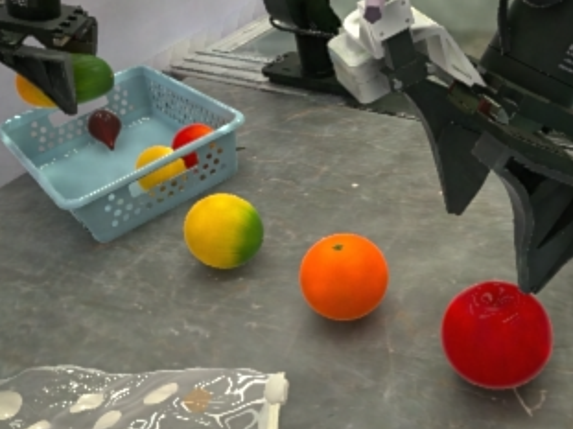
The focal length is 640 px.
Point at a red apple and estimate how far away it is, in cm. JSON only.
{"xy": [487, 334], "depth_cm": 43.7}
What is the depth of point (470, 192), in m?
0.450
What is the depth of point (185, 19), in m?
1.141
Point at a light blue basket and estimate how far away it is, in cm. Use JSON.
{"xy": [94, 201], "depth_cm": 68.6}
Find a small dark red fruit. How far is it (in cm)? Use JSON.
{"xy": [107, 131], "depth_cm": 91.0}
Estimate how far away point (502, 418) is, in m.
0.453
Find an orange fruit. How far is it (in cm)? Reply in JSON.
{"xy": [330, 267], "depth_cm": 52.1}
